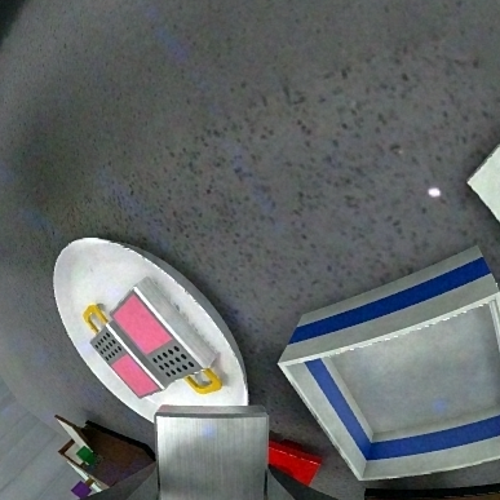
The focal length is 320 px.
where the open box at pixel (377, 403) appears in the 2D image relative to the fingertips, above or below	above
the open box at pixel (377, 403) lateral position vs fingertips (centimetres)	right by 9.5
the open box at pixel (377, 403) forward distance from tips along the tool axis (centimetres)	3.2
